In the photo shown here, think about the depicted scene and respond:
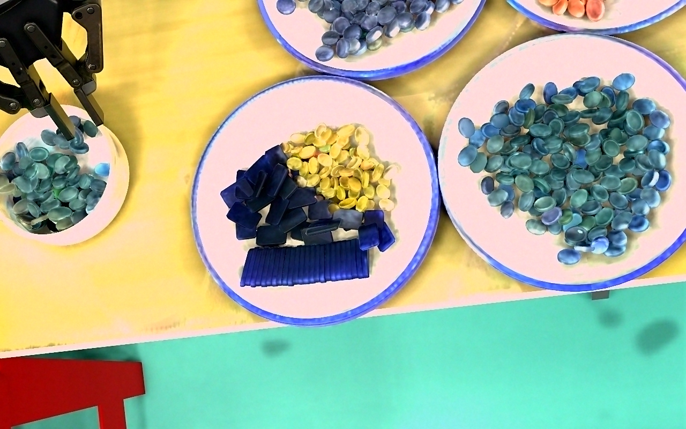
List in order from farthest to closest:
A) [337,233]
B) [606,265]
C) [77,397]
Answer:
[77,397] > [337,233] > [606,265]

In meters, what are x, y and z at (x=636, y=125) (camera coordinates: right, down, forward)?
(0.233, -0.070, 0.825)

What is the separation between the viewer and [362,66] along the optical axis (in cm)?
88.3

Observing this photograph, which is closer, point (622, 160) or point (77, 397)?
point (622, 160)

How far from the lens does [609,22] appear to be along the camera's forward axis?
2.789ft

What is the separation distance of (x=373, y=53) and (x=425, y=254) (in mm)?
182

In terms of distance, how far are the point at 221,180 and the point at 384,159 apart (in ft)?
0.467

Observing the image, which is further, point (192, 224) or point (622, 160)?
point (192, 224)

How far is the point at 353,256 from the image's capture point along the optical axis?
85.1 centimetres

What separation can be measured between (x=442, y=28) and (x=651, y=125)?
0.626ft

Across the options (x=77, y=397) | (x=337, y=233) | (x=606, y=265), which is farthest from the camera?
(x=77, y=397)

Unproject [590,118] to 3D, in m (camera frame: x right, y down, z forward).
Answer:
(0.201, -0.078, 0.843)

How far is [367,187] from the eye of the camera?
86.7 centimetres

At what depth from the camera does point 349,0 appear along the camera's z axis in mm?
902

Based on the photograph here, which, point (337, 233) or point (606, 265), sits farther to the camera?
point (337, 233)

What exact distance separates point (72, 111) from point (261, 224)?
0.199 m

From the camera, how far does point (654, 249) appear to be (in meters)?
0.792

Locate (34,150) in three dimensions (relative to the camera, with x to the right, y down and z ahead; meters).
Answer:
(-0.277, -0.057, 0.932)

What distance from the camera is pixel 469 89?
0.855m

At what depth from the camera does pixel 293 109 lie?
0.894 m

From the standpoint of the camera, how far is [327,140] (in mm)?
879

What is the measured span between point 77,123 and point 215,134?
0.133m

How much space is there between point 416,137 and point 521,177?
0.093 m
